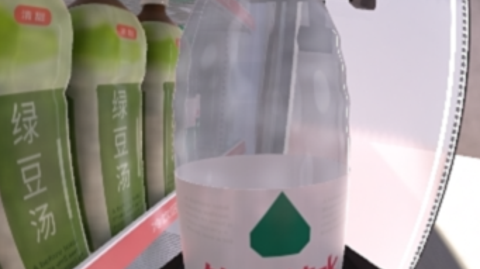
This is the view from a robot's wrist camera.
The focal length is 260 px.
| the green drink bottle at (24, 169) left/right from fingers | Left by 12.8 cm |
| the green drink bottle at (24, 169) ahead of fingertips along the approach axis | 0.7 cm |
